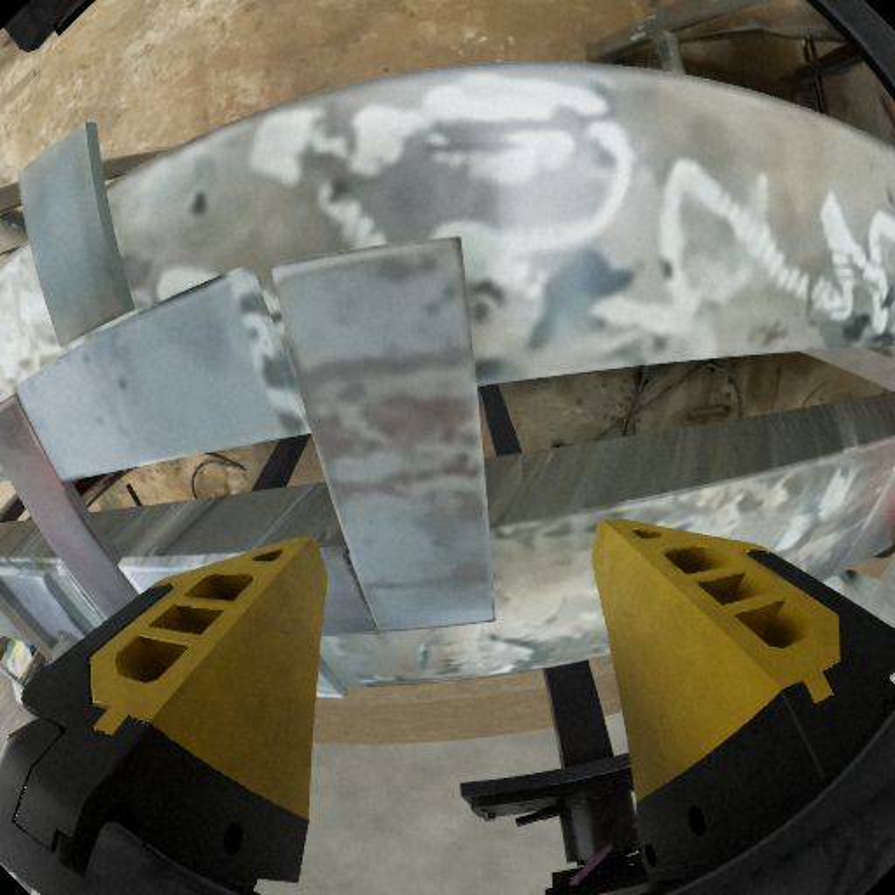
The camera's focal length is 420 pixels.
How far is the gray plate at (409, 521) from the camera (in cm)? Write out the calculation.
Actual size ≈ 4.1 cm
Edge pixels: (316, 446), (480, 428)
Size in the image = √((480 - 316)² + (446 - 428)²) = 165 px
Distance = focal length × actual size / size in the image = 420 × 4.1 / 165 = 10.4 cm
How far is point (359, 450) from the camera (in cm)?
10.2
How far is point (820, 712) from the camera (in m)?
0.03
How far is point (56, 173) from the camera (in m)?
0.06
